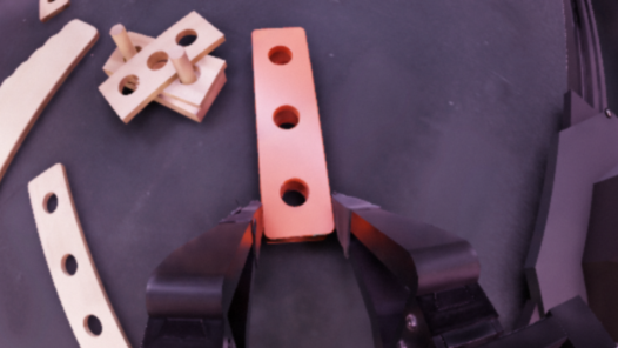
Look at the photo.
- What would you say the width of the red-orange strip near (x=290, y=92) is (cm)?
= 2.9
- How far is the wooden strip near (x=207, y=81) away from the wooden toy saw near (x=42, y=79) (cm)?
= 12.5
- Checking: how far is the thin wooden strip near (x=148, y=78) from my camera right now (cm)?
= 15.0
